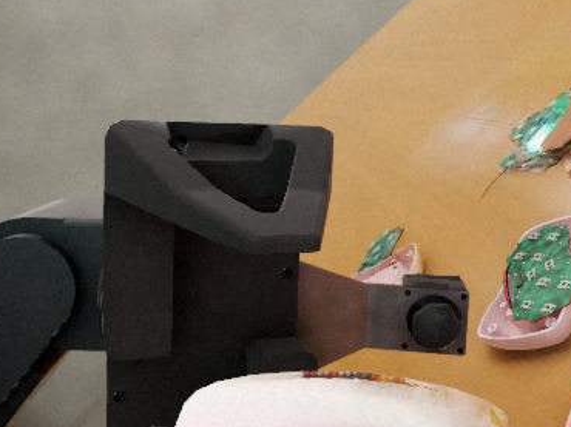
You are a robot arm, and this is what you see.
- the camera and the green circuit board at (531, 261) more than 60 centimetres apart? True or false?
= false
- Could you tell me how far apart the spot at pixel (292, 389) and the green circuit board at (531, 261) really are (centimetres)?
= 29.1
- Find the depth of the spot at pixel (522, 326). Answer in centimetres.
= 34.3
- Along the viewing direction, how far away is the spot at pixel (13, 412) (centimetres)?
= 29.4
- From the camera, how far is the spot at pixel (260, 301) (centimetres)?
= 23.5
